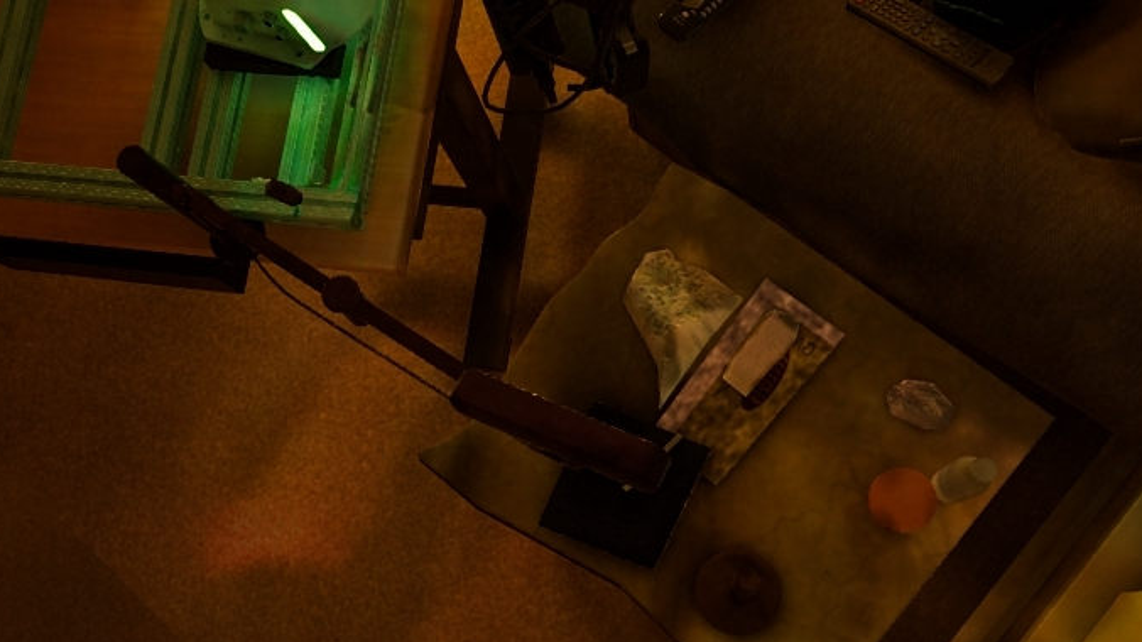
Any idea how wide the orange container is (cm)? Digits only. 7.4
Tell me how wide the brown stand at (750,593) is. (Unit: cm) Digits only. 10.0
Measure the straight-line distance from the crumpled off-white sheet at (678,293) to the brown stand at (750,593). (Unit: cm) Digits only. 37.4
